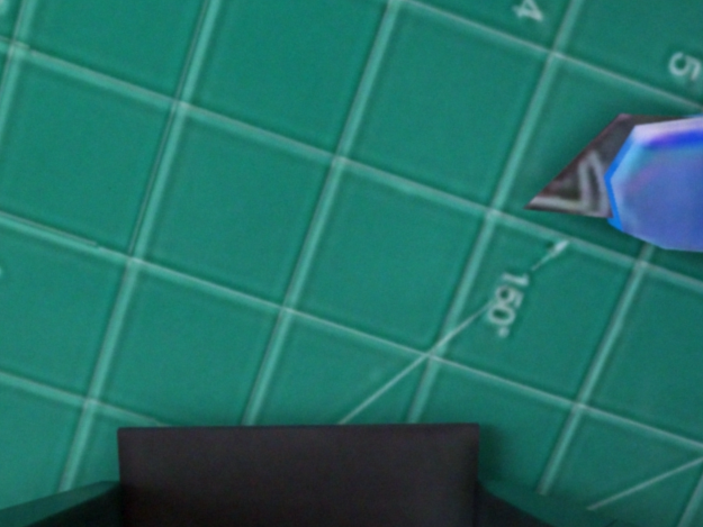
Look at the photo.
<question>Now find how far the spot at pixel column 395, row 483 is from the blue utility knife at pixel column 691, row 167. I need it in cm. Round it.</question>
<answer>around 7 cm</answer>
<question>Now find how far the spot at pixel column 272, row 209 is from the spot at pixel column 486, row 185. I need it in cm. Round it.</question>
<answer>around 3 cm</answer>
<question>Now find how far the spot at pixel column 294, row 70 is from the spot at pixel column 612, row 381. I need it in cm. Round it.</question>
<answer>around 7 cm</answer>
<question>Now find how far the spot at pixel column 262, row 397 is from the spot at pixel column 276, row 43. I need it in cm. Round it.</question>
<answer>around 6 cm</answer>
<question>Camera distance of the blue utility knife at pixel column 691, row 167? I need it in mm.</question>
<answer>around 124 mm</answer>
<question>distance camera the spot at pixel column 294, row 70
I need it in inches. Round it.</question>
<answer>around 5 in</answer>
